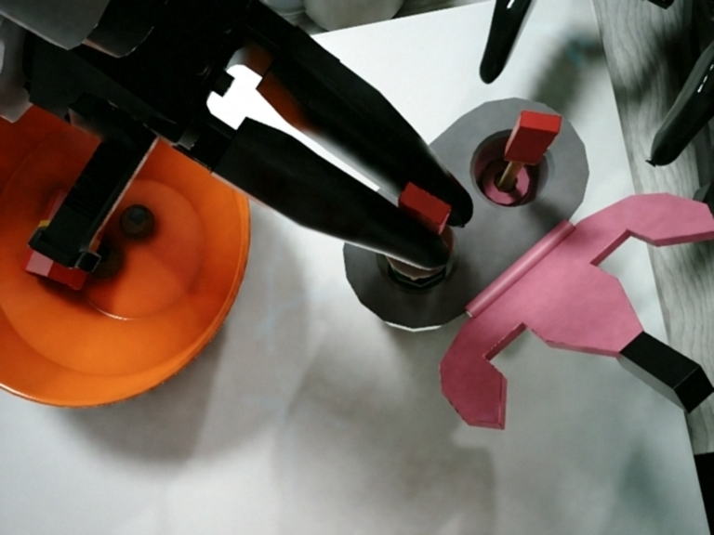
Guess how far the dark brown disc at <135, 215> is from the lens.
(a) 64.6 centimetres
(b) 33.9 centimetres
(b)
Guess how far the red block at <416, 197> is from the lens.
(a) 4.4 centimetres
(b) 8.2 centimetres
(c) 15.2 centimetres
(c)
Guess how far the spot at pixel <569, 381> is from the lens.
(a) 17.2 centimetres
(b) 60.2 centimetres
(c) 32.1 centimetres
(c)
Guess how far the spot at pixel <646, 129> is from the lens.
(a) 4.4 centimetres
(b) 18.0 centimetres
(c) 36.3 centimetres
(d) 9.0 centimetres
(c)
